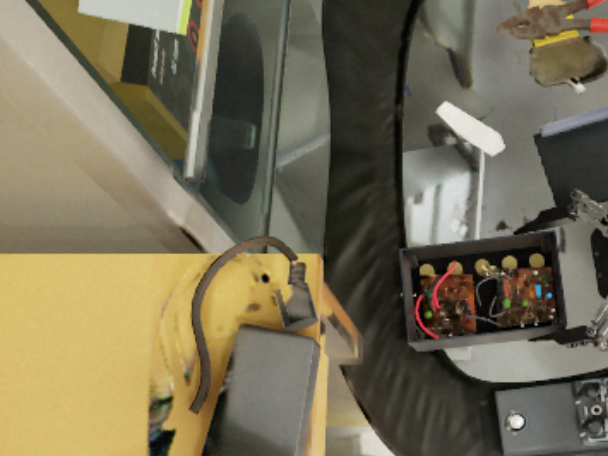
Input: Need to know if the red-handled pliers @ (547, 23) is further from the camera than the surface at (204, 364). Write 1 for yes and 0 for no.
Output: 1
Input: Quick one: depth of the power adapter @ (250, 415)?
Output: about 0.97m
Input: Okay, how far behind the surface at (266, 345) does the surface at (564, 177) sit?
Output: about 0.32m
